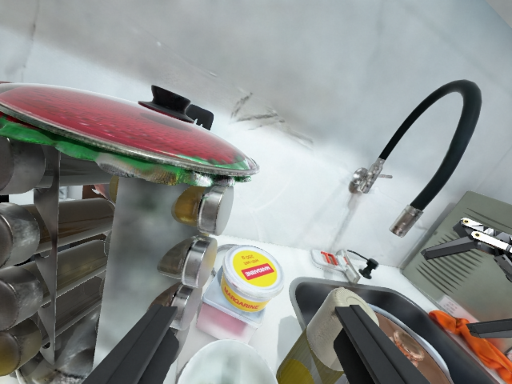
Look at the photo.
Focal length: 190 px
Input: I need to center on the large glass lid seen at (101, 126). Shift left or right?
A. right
B. left
Output: B
Input: State the gripper-frame displacement from the fingertips to the spice jar seen at (198, 262).
A. left by 4.9 centimeters; up by 0.1 centimeters; forward by 5.5 centimeters
B. right by 4.9 centimeters; up by 0.1 centimeters; forward by 5.5 centimeters
Output: A
Input: Determine the vertical component, in the gripper camera image, of the large glass lid seen at (101, 126)'s offset from the gripper's pointing line.
A. up by 10.4 centimeters
B. down by 10.4 centimeters
Output: A
Input: I need to know whether the point at (12, 347) is less than 16 centimeters from the hand's fingertips.
A. Yes
B. No
Output: B
